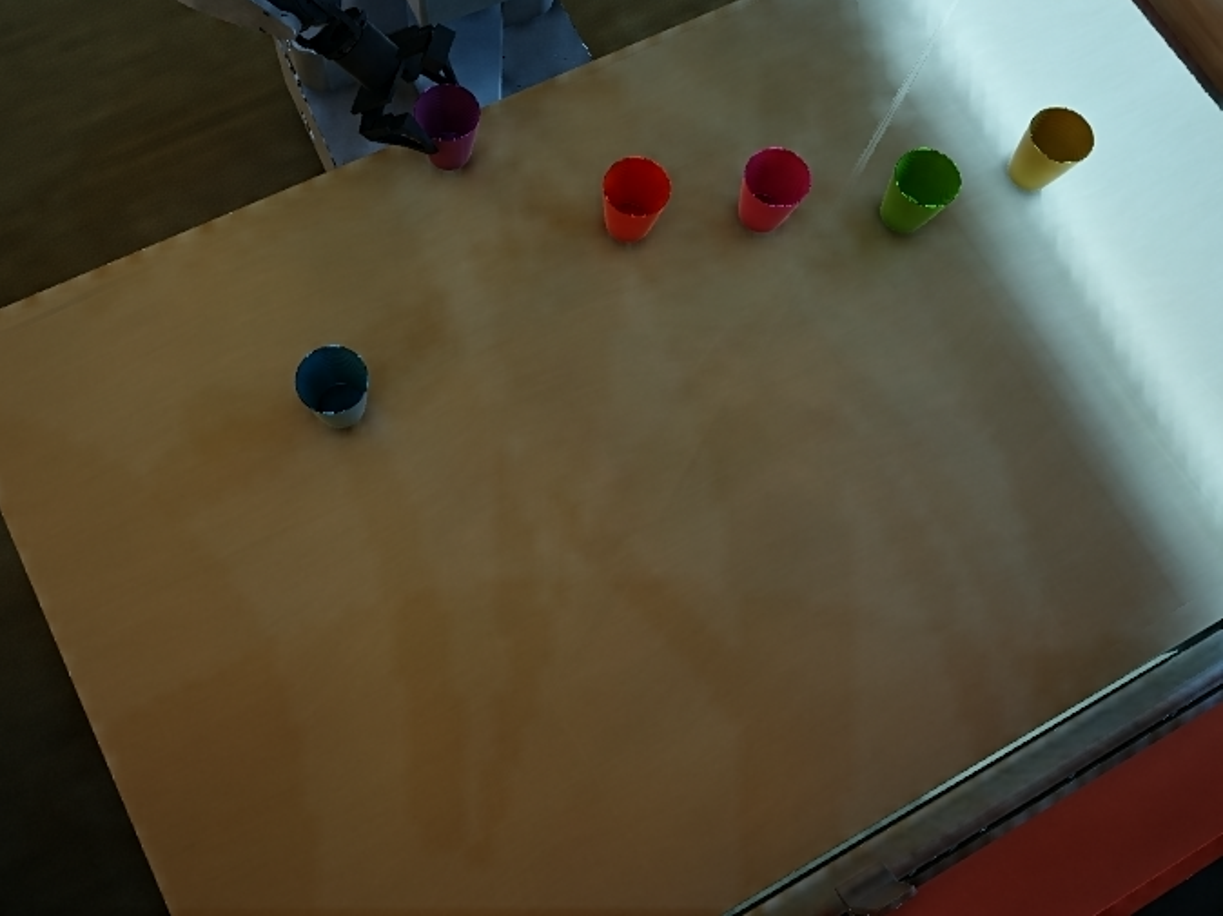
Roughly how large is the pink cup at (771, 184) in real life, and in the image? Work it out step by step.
Actual size ≈ 9.6 cm
Opposite edges: (740, 215), (800, 156)
Apparent size = √((800 − 740)² + (215 − 156)²) = 84 px
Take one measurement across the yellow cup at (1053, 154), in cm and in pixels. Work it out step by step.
Actual size ≈ 6.8 cm
Opposite edges: (1027, 128), (1068, 170)
Apparent size = √((1068 − 1027)² + (170 − 128)²) = 59 px
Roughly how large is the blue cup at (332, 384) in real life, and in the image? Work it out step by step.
Actual size ≈ 8.5 cm
Opposite edges: (332, 346), (332, 425)
Apparent size = 425 − 346 = 79 px
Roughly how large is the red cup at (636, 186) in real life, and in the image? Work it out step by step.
Actual size ≈ 9.6 cm
Opposite edges: (636, 157), (636, 240)
Apparent size = 240 − 157 = 83 px
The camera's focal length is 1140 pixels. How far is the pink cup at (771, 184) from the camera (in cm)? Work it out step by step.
Distance from the camera = focal length × actual size / apparent size = 1140 × 9.6 / 84 = 130.3 cm
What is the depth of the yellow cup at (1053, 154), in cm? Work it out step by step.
Distance from the camera = focal length × actual size / apparent size = 1140 × 6.8 / 59 = 131.4 cm
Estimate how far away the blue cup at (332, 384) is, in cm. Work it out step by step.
Distance from the camera = focal length × actual size / apparent size = 1140 × 8.5 / 79 = 122.7 cm
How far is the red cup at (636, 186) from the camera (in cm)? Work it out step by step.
Distance from the camera = focal length × actual size / apparent size = 1140 × 9.6 / 83 = 131.9 cm
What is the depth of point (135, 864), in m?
1.793
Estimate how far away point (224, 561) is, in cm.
121.7
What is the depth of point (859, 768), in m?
1.171
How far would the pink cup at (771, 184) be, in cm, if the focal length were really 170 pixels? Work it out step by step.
Distance from the camera = focal length × actual size / apparent size = 170 × 9.6 / 84 = 19.4 cm
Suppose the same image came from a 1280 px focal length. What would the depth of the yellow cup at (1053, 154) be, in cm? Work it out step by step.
Distance from the camera = focal length × actual size / apparent size = 1280 × 6.8 / 59 = 147.5 cm
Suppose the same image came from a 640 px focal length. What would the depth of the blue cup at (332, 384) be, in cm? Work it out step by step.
Distance from the camera = focal length × actual size / apparent size = 640 × 8.5 / 79 = 68.9 cm
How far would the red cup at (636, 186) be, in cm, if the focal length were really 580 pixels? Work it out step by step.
Distance from the camera = focal length × actual size / apparent size = 580 × 9.6 / 83 = 67.1 cm
